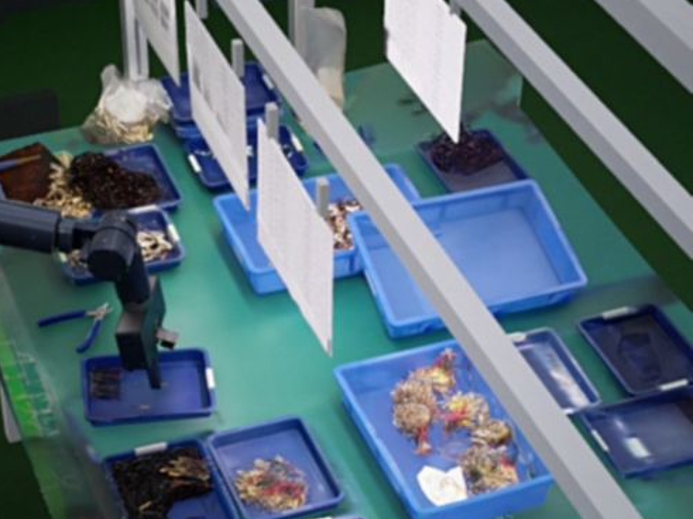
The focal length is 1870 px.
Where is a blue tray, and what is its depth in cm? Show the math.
Position in the image: (189, 391)
Edges: (81, 392), (212, 381)
Size in pixels = √((212 − 81)² + (392 − 381)²) = 131 px
Physical size ≈ 21.8 cm
Distance from the camera = focal length × physical size ÷ size in pixels = 1870 × 21.8 ÷ 131 = 311.2 cm
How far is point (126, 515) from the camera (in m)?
2.867
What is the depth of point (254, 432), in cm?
303.0
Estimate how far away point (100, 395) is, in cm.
311.9
